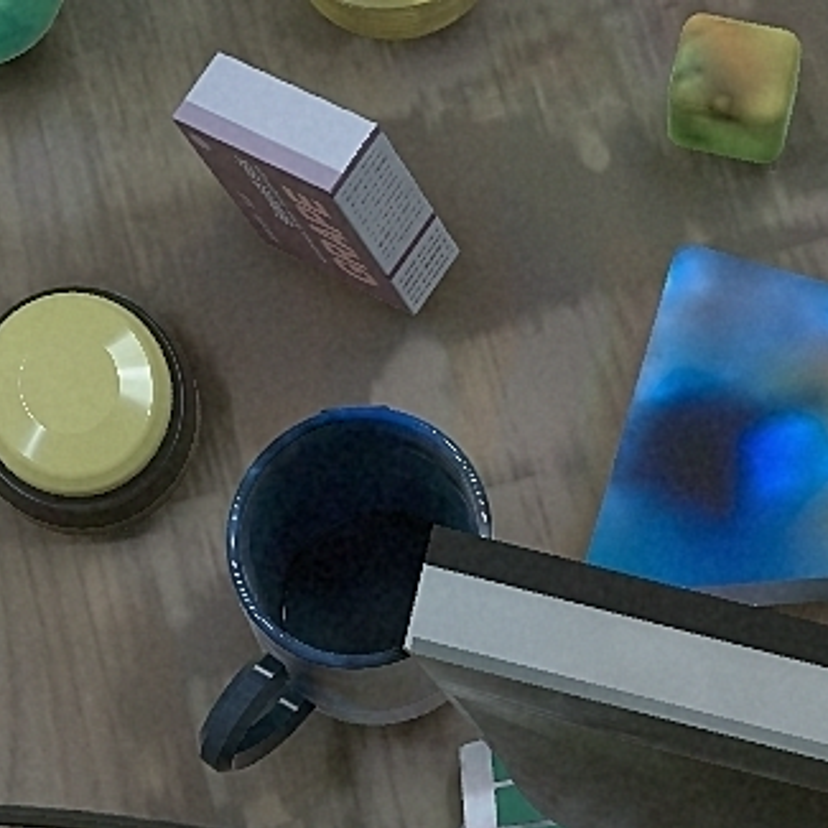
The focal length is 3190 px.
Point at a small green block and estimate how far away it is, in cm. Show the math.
Pixel: (717, 82)
Opposite edges: (672, 76), (794, 100)
Size in the image = √((794 - 672)² + (100 - 76)²) = 124 px
True size ≈ 4.3 cm
Distance = focal length × true size / size in the image = 3190 × 4.3 / 124 = 110.6 cm
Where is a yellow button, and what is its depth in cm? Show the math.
Pixel: (64, 426)
Opposite edges: (41, 290), (121, 529)
Size in the image = √((121 - 41)² + (529 - 290)²) = 252 px
True size ≈ 8.4 cm
Distance = focal length × true size / size in the image = 3190 × 8.4 / 252 = 106.3 cm
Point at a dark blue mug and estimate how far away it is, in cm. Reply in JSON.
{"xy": [350, 602], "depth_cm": 105.9}
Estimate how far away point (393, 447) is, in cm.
100.0
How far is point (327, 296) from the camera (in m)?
1.088
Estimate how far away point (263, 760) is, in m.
1.056
